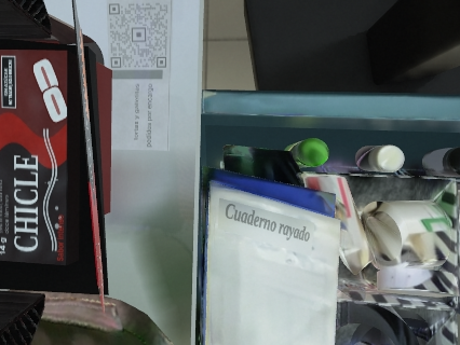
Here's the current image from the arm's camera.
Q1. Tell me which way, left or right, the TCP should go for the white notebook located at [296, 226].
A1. right

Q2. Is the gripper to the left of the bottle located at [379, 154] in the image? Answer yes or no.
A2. yes

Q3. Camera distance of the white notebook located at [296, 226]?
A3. 30.5 centimeters

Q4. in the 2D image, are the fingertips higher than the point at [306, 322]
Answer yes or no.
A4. yes

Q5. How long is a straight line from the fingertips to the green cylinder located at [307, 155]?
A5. 20.4 centimeters

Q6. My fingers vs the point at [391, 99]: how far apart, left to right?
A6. right by 19.9 centimeters

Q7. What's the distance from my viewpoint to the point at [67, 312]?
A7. 21.1 centimeters

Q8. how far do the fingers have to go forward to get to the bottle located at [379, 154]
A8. 15.1 centimeters

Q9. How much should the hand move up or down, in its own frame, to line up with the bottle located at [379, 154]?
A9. up by 1.1 centimeters

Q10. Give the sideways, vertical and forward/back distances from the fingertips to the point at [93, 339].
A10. right by 1.5 centimeters, down by 9.1 centimeters, forward by 2.4 centimeters

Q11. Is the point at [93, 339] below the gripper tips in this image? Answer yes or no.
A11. yes

